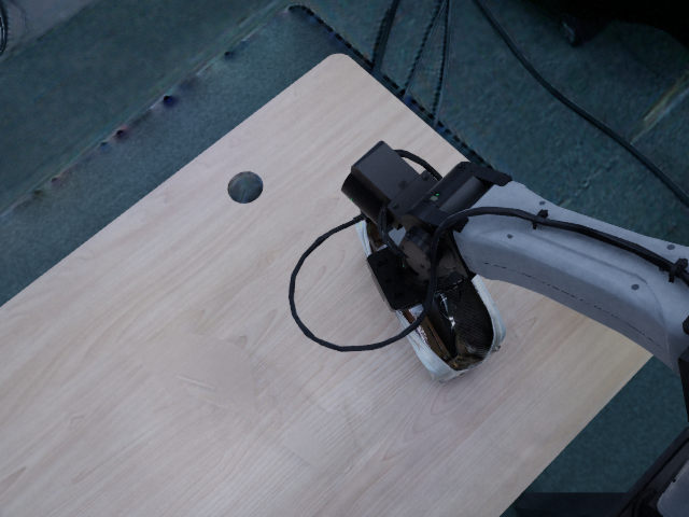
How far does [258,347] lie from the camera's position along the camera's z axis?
75.4cm

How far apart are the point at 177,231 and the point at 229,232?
0.072 m

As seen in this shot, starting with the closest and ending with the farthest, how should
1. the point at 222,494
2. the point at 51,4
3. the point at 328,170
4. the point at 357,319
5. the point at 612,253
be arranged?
the point at 612,253, the point at 222,494, the point at 357,319, the point at 328,170, the point at 51,4

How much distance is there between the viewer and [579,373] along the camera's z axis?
722 mm

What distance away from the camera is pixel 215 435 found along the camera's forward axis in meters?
0.718

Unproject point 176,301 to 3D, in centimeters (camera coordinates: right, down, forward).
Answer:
(-21.7, 5.5, 78.2)

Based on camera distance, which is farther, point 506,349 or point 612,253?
point 506,349

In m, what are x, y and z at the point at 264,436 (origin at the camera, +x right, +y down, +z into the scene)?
(-0.094, 0.210, 0.715)

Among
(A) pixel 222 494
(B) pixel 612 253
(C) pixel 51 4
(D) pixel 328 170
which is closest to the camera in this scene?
(B) pixel 612 253

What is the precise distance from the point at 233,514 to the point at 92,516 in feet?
0.533

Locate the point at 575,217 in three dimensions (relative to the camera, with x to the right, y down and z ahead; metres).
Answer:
(0.150, -0.027, 0.395)

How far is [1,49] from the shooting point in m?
1.751

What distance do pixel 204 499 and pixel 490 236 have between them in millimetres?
477

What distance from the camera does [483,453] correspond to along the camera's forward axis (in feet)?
2.279

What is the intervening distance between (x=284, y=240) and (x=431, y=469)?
1.105 feet

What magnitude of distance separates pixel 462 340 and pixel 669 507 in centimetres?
26.2

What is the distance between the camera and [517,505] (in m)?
1.221

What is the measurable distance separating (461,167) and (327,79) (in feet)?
1.547

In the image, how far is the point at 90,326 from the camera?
2.543 feet

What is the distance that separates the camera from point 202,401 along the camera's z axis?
733 millimetres

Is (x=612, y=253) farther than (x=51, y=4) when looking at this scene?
No

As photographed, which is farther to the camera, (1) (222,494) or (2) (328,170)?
(2) (328,170)

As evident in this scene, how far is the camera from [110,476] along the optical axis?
0.708m
